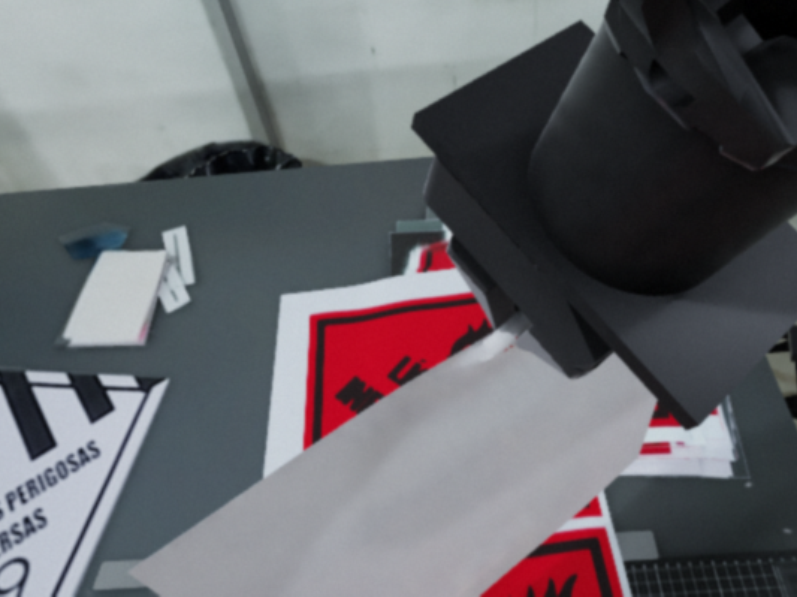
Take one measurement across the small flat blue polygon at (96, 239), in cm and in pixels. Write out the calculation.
Real size ~ 9.1 cm
Endpoints: (66, 249), (129, 229)
Size in the image = sqrt((129 - 66)**2 + (249 - 229)**2) = 66 px
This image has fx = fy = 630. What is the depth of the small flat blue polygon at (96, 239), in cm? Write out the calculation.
Distance from the camera = focal length * real size / size in the image = 630 * 9.1 / 66 = 86.9 cm
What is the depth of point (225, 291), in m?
0.833
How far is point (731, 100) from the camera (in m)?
0.086
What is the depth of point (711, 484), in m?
0.608
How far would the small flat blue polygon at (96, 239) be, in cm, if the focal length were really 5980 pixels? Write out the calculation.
Distance from the camera = focal length * real size / size in the image = 5980 * 9.1 / 66 = 824.5 cm
